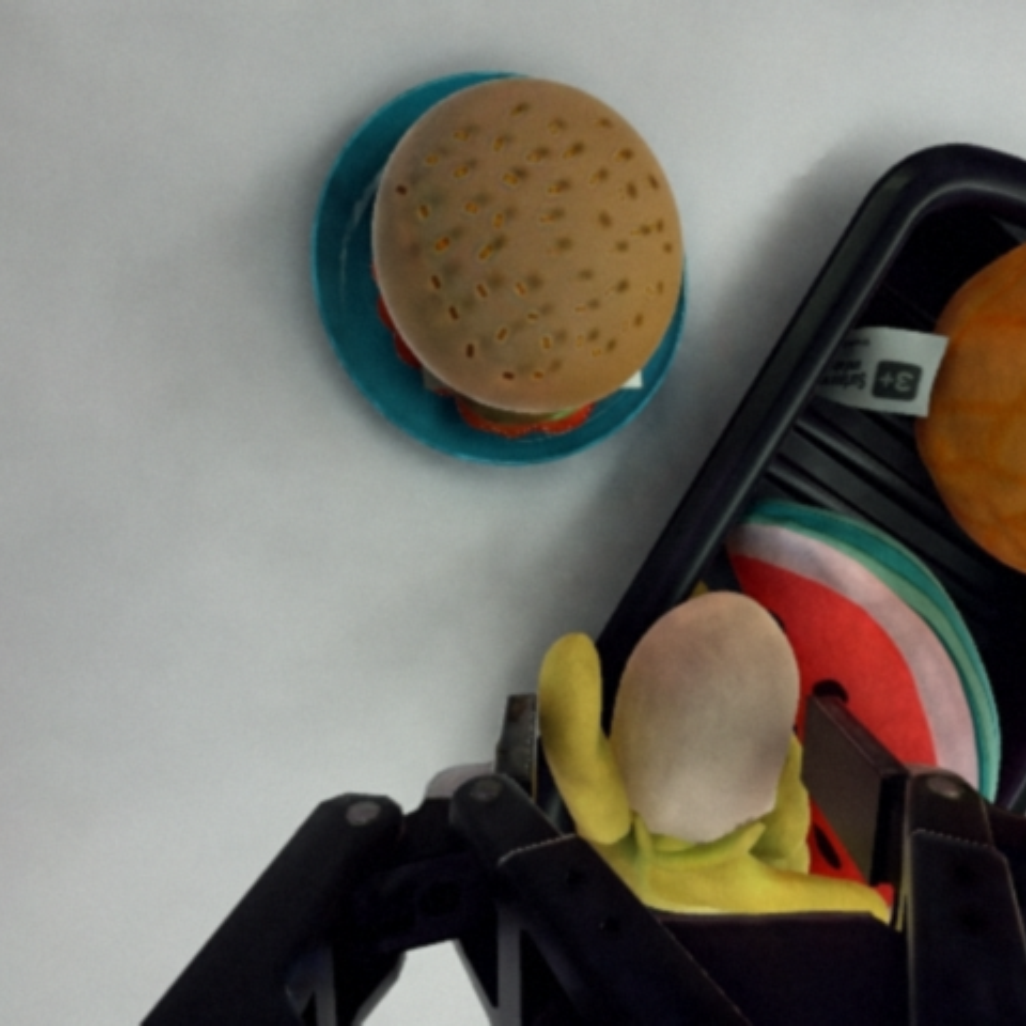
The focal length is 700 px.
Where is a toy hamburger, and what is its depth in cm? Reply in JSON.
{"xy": [511, 315], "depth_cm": 13.3}
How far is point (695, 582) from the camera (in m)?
0.184
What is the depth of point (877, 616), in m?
0.176
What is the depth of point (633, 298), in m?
0.139
